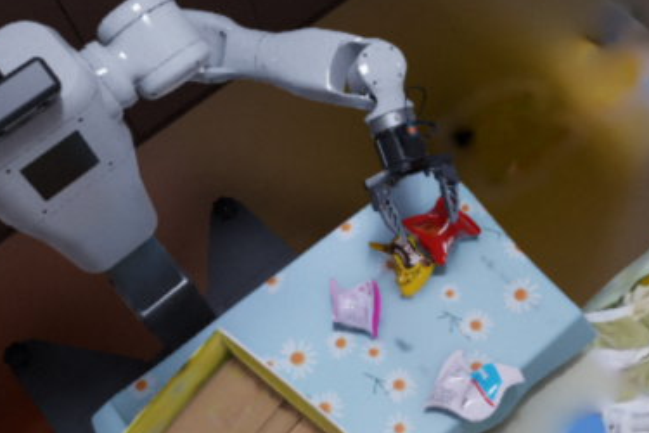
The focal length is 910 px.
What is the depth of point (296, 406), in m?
1.513
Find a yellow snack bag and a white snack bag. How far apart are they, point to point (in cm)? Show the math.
Yellow snack bag: pixel (407, 257), depth ≈ 160.9 cm
White snack bag: pixel (450, 383), depth ≈ 148.5 cm
Offset in the image plane ≈ 21.6 cm
Depth offset = 160.9 − 148.5 = 12.4 cm
Straight-line distance = √(offset in the image plane² + depth offset²) = √(21.6² + 12.4²) = 24.9 cm
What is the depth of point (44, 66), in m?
1.046
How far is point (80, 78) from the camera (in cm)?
113.2
